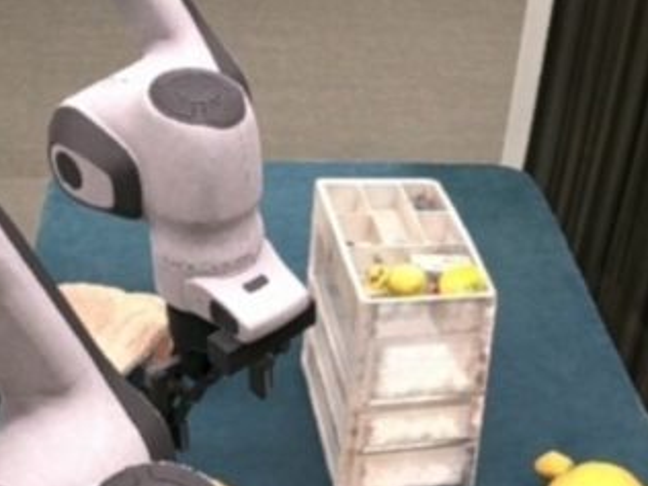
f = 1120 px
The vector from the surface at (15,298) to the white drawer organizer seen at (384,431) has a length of 54.7 cm.
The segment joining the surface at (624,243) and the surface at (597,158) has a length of 17.0 cm.
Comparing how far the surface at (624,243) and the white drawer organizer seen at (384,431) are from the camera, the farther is the surface at (624,243).
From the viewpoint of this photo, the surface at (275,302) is 86.4 cm away.
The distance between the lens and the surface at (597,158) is 210.5 cm.
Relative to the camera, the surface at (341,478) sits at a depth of 109.1 cm.
